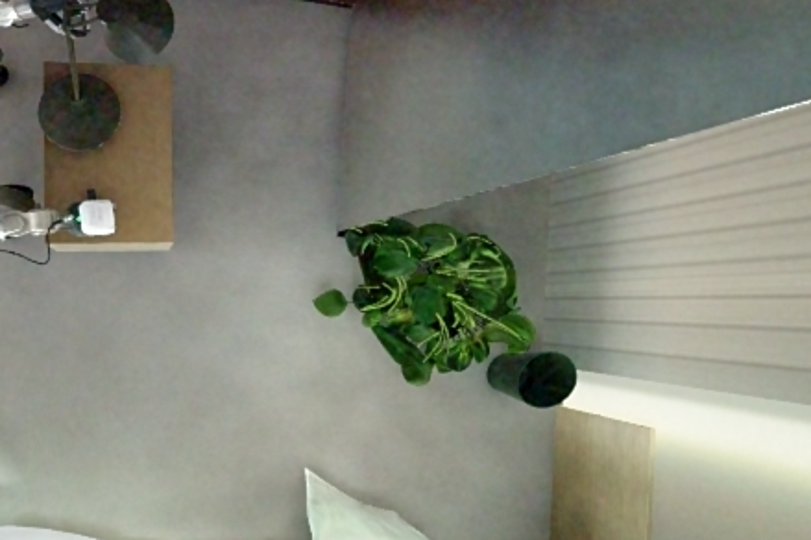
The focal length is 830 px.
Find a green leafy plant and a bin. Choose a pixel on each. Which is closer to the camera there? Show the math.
Green leafy plant: at (433, 306), depth ≈ 241.2 cm
Bin: at (538, 368), depth ≈ 278.6 cm
Comparison: 241.2 < 278.6
Answer: green leafy plant
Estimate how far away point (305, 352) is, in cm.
269.8
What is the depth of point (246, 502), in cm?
263.0
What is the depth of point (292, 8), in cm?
275.6
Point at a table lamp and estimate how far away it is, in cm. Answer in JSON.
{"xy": [67, 108], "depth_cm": 210.3}
